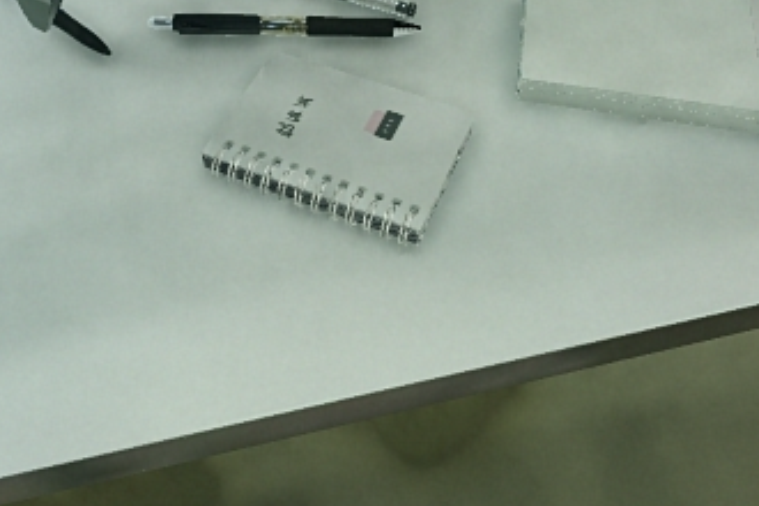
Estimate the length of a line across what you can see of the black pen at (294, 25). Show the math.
Physical size ≈ 15.1 cm
Endpoints: (147, 22), (420, 28)
Apparent size = sqrt((420 - 147)^2 + (28 - 22)^2) = 273 px
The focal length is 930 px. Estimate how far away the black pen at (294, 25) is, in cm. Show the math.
Depth = focal length * physical size / apparent size = 930 * 15.1 / 273 = 51.4 cm
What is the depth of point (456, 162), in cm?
45.5
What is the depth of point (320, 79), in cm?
48.0
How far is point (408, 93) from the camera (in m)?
0.473
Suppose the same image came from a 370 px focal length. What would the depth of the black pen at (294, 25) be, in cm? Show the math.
Depth = focal length * physical size / apparent size = 370 * 15.1 / 273 = 20.5 cm
